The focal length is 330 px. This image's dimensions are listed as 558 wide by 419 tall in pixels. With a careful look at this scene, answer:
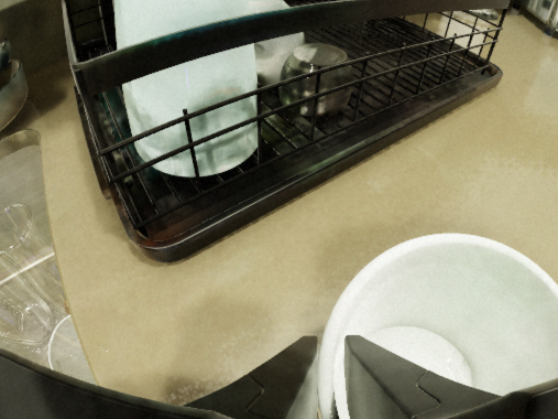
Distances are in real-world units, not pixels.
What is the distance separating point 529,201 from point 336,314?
0.764ft

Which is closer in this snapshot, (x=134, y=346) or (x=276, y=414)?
(x=276, y=414)

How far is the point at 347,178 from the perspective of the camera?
9.05 inches

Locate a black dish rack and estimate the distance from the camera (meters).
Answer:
(280, 170), 0.225 meters

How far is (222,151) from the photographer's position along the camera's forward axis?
189mm

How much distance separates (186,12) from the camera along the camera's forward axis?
128 millimetres

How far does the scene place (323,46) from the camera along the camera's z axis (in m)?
0.24

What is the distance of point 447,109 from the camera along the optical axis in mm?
273

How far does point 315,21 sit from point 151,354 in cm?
19.0

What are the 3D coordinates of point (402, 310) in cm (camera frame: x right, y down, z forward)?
(5.1, 4.4, 12.9)

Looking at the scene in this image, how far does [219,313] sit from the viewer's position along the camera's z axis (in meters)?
0.17

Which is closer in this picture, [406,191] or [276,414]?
[276,414]

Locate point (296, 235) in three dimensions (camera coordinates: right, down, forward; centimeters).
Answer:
(1.0, 1.6, 19.9)

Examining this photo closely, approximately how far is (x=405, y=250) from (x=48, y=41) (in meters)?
0.48

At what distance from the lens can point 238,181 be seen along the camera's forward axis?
21.8 cm

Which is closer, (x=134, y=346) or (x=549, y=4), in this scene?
(x=134, y=346)

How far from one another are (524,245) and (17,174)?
48.8 centimetres

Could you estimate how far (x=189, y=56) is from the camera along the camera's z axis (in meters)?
0.13
